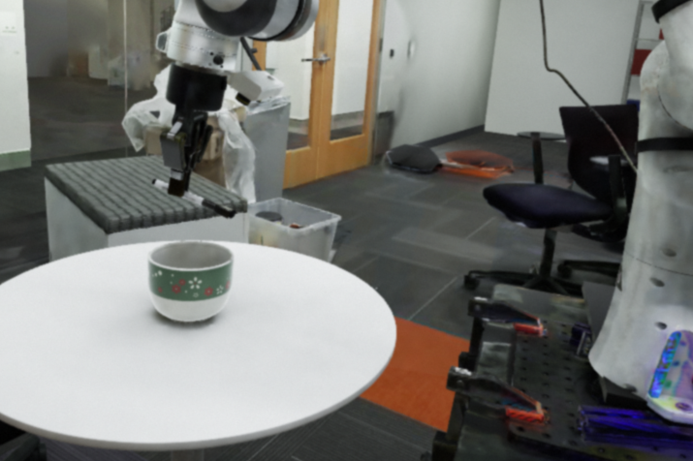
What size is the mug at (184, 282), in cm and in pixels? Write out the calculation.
Real size: about 11.4 cm
Edges: (148, 282), (232, 282)
Size in pixels = 232 - 148 = 84 px
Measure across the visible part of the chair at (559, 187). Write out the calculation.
Real size: about 87.1 cm
Edges: (537, 288), (578, 106)
Size in pixels = sqrt((578 - 537)^2 + (288 - 106)^2) = 187 px
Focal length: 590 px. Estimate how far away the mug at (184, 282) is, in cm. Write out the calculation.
Distance from the camera = focal length * real size / size in pixels = 590 * 11.4 / 84 = 80.1 cm
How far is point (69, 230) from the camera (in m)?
2.087
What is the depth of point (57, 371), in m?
0.691
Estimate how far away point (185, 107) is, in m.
0.755
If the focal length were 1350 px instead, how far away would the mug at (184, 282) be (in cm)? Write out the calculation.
Distance from the camera = focal length * real size / size in pixels = 1350 * 11.4 / 84 = 183.2 cm
